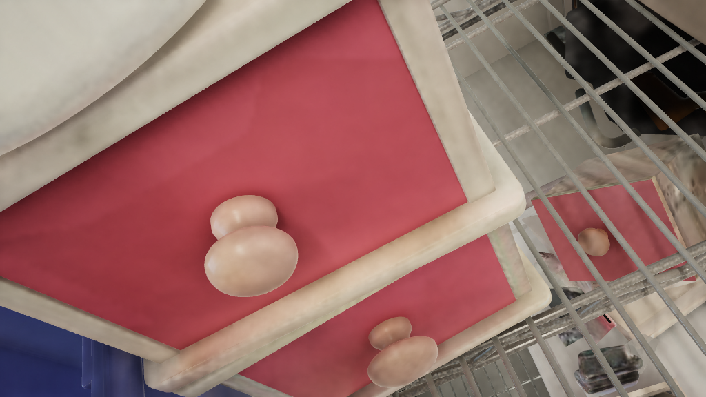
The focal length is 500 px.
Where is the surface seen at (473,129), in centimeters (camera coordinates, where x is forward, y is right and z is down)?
(13.9, 3.3, -1.9)

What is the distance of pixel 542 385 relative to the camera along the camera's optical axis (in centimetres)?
88.7

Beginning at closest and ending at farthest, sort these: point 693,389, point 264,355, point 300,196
point 300,196, point 264,355, point 693,389

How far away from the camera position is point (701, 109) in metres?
0.637

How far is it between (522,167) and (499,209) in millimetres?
156

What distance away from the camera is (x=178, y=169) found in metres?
0.120

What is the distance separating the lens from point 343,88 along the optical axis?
0.383 feet

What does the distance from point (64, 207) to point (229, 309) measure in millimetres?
69

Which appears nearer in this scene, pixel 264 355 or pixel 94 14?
pixel 94 14

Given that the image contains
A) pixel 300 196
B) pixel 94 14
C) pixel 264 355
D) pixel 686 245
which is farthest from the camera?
pixel 686 245

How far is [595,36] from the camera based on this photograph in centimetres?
76.1

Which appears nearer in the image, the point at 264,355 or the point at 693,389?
the point at 264,355

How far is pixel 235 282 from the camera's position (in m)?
0.123

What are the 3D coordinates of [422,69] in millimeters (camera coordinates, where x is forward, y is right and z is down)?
(118, 16, -30)

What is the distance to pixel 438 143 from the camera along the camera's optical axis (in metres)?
0.140

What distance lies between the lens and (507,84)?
4.149ft

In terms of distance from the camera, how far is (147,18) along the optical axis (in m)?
0.080

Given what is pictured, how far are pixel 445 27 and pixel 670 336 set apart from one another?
456 millimetres

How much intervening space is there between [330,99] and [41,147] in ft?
0.196

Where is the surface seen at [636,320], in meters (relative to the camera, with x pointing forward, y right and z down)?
(0.531, 0.299, 0.128)

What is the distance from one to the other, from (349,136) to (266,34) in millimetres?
42

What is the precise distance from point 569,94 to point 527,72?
933mm

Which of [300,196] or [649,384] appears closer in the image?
[300,196]
